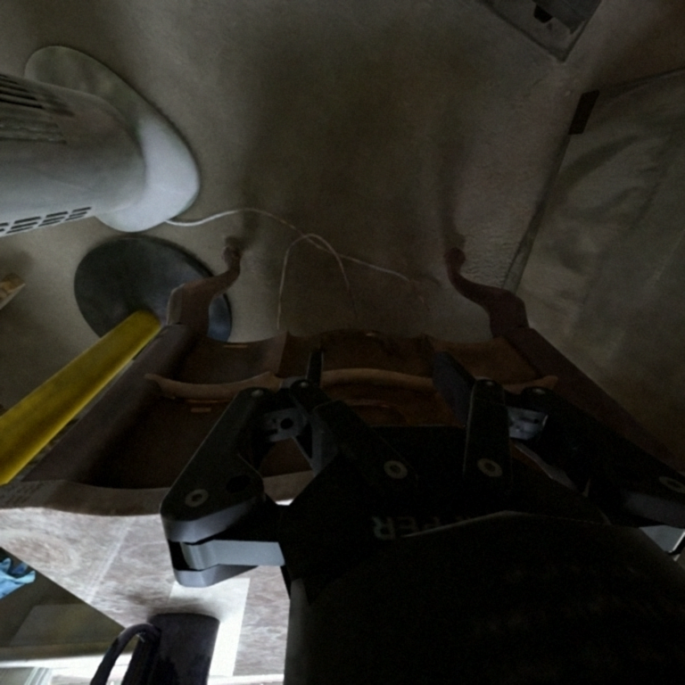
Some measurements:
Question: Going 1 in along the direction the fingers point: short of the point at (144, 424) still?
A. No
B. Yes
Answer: B

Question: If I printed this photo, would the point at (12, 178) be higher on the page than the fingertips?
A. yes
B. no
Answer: A

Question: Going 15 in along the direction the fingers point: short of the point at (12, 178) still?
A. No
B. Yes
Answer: A

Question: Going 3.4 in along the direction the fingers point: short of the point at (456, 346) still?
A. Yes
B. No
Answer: A

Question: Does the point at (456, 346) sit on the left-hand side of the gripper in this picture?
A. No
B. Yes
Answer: A

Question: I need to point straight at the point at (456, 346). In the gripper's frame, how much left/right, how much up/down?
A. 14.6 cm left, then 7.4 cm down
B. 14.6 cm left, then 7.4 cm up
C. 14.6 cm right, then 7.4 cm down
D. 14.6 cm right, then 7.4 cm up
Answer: C

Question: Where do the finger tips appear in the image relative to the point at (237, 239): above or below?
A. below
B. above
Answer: A

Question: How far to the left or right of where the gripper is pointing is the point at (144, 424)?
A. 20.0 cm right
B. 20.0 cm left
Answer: B

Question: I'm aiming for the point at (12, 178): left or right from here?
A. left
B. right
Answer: A

